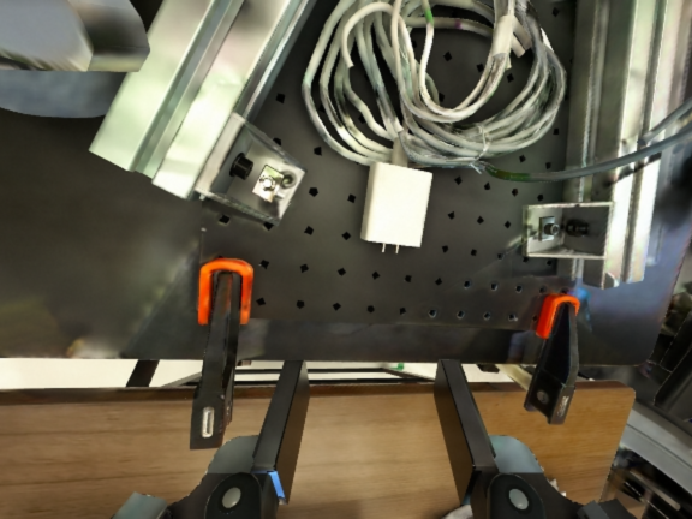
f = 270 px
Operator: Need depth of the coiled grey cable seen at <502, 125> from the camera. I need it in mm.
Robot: 170 millimeters
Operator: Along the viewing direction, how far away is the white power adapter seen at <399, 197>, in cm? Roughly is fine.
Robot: 17 centimeters
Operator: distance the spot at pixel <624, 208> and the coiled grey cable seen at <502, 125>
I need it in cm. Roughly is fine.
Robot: 10 centimeters
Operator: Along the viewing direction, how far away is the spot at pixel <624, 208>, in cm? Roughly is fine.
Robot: 17 centimeters
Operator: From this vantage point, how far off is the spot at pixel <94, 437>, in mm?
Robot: 201 millimeters
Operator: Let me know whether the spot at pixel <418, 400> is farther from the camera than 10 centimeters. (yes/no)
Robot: yes
